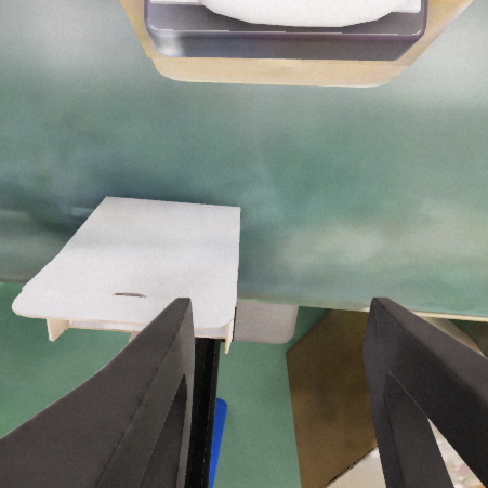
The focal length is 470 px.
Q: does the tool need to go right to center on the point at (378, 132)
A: Yes
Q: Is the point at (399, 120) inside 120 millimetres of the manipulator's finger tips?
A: No
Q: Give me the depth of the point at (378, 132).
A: 337 millimetres
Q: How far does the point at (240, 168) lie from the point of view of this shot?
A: 350 millimetres
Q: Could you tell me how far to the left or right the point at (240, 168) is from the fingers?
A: Left by 9 millimetres
